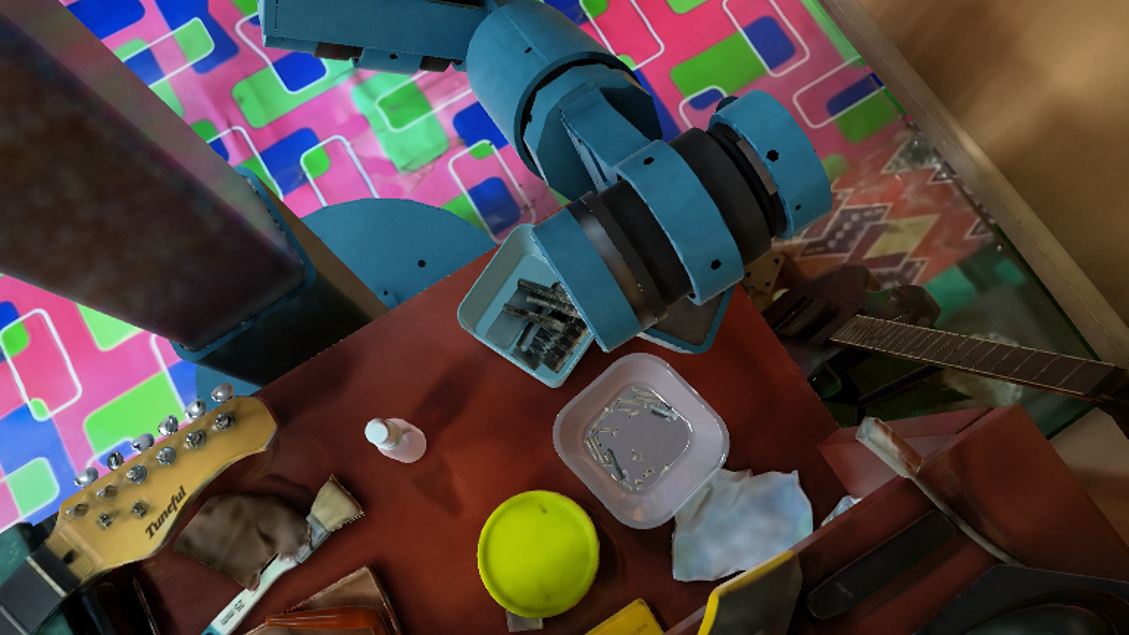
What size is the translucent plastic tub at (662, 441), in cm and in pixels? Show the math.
Real size ≈ 12.0 cm
Edge pixels: (589, 385), (694, 495)
Size in the image = √((694 − 589)² + (495 − 385)²) = 152 px
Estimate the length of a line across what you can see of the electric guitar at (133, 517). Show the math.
Real size ≈ 7.4 cm
Edge pixels: (105, 474), (157, 553)
Size in the image = √((157 − 105)² + (553 − 474)²) = 95 px
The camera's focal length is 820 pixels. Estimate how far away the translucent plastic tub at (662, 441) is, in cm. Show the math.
Distance from the camera = focal length × real size / size in the image = 820 × 12.0 / 152 = 64.7 cm
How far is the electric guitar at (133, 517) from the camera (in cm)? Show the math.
Distance from the camera = focal length × real size / size in the image = 820 × 7.4 / 95 = 63.9 cm
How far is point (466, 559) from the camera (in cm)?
67.4
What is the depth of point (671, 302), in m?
0.303
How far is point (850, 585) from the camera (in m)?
0.400
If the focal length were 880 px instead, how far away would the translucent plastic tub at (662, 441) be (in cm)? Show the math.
Distance from the camera = focal length × real size / size in the image = 880 × 12.0 / 152 = 69.5 cm
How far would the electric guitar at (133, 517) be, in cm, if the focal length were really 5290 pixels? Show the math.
Distance from the camera = focal length × real size / size in the image = 5290 × 7.4 / 95 = 412.1 cm
